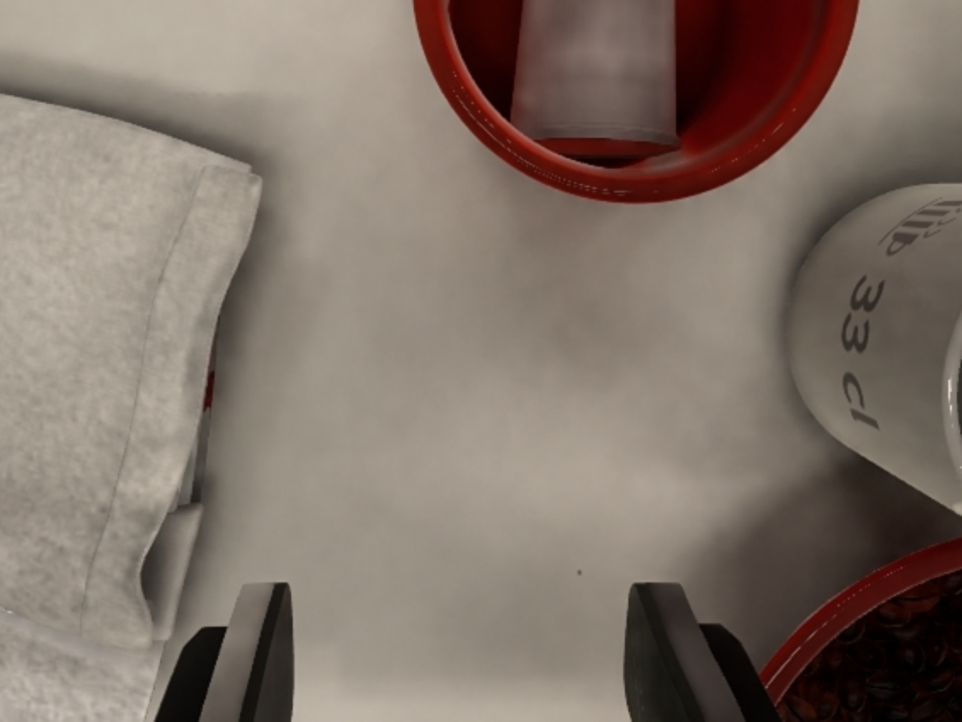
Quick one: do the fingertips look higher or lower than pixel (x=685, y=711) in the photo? Higher.
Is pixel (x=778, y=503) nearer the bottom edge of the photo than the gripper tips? No.
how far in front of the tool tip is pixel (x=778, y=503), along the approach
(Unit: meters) 0.139 m.
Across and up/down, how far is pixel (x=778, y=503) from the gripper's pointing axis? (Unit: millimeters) Right 100 mm; down 49 mm.
